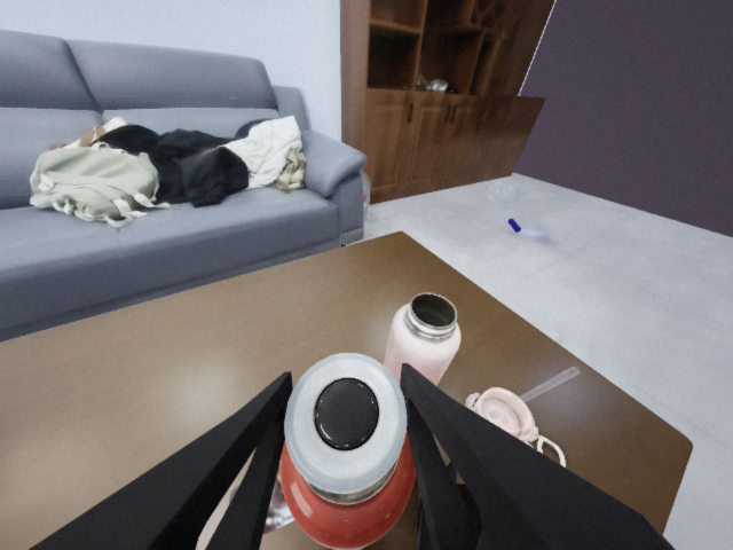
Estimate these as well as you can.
Along the viewing direction, how far away is the white garment at [262, 165]? A rough figure will do.
Around 113cm.

In terms of depth, which comes first from the camera: the pink lid at [488, 407] or the green backpack at [70, 185]?
The pink lid.

distance the spot at [112, 141] and the green backpack at [70, 185]
A rough figure will do.
Around 23cm.

Which sits further from the lens, the spot at [206, 190] or the checked cloth at [296, 172]?
The checked cloth at [296, 172].

